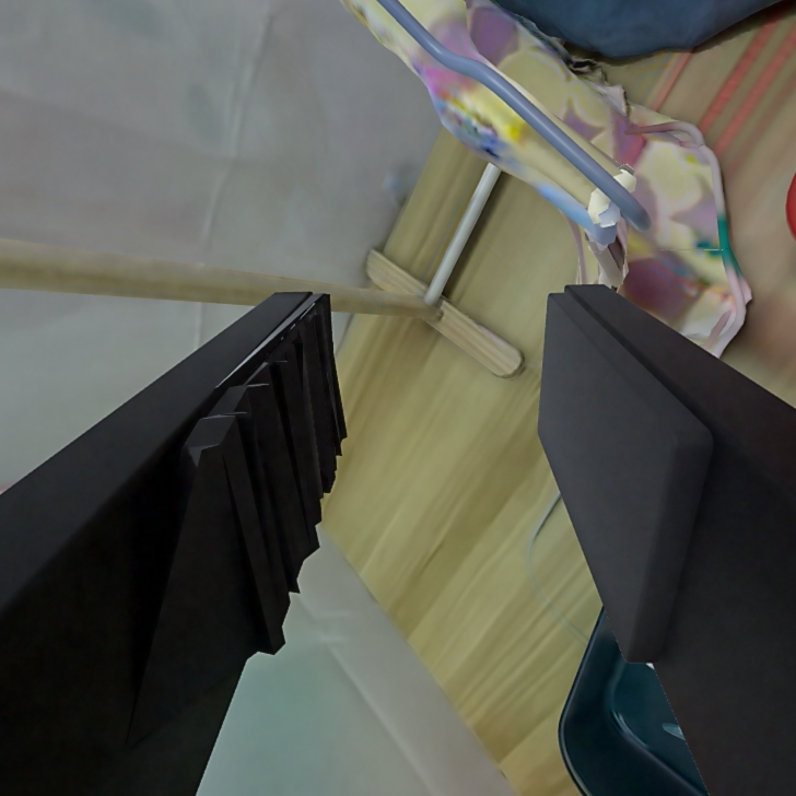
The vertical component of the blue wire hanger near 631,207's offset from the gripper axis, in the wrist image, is 1.0 inches up.
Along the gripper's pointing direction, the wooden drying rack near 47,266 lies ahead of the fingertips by 5.2 inches.
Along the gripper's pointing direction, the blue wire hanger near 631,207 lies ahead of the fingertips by 1.2 inches.
